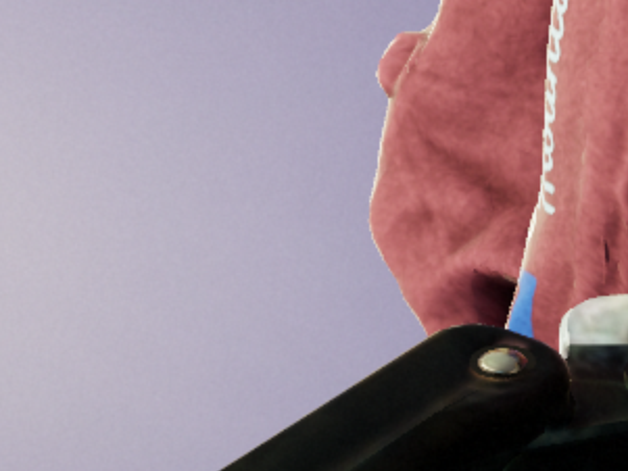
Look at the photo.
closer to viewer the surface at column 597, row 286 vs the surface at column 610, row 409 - The surface at column 610, row 409
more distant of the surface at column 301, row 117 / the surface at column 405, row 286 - The surface at column 301, row 117
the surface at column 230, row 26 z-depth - 84.2 cm
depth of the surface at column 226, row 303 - 80.0 cm
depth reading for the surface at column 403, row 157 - 31.4 cm
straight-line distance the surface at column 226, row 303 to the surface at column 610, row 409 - 68.3 cm
